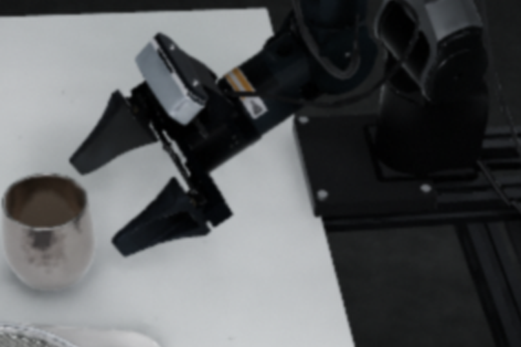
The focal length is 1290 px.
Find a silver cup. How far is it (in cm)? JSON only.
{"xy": [53, 240], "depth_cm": 100.8}
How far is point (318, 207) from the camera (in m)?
1.134
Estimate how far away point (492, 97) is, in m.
2.529
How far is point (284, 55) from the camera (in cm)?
102.4
